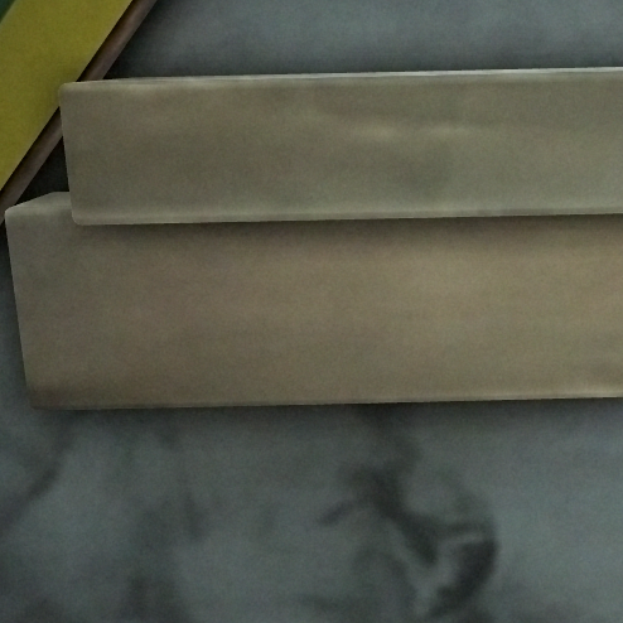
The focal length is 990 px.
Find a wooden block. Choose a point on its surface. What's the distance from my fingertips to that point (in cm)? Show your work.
Where the fingertips would meet: at (356, 446), depth ≈ 12.4 cm
Wooden block: at (300, 121), depth ≈ 10.2 cm
Forward = object depth − fingertip depth = 10.2 − 12.4 = -2.2 cm
Right of the fingertips ≈ -0.4 cm
Down from the fingertips ≈ -3.7 cm
Distance = √(forward² + right² + down²) = √((-2.2)² + (-0.4)² + (-3.7)²) = 4.3 cm
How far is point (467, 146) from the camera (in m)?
0.103
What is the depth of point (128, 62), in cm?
12.6
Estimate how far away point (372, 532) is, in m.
0.142
